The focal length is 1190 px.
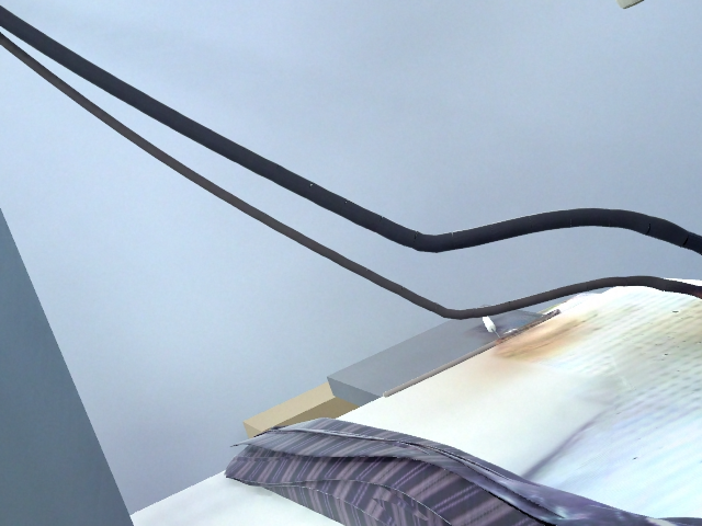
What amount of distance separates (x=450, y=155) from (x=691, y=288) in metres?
1.241

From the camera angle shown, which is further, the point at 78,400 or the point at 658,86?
the point at 658,86

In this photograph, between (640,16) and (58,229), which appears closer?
(58,229)

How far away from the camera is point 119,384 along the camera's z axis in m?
2.378

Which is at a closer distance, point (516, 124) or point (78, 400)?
point (78, 400)

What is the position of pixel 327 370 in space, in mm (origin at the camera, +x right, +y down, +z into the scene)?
(-50, 227, 2506)

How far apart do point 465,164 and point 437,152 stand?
7.1 centimetres

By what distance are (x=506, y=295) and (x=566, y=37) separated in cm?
58.8

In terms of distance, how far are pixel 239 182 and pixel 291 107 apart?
0.189 metres

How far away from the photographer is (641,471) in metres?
1.141

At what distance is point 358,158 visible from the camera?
2.513 metres

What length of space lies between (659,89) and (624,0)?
1.272 meters

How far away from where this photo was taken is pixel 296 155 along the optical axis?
8.113 ft

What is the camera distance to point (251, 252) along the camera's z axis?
245.1 cm

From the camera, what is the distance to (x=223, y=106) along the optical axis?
2.424 meters

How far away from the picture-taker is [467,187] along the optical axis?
2589 mm

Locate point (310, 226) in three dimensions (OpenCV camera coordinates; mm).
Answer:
(-83, -77, 2487)

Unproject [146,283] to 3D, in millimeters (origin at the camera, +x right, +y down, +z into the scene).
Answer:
(-409, 41, 2389)

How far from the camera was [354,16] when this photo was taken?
2.501 m

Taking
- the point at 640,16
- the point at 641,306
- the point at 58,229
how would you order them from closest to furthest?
the point at 641,306 → the point at 58,229 → the point at 640,16

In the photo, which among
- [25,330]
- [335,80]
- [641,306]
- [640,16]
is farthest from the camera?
[640,16]

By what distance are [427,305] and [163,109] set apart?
0.379 meters

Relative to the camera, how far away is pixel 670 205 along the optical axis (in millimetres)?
2739
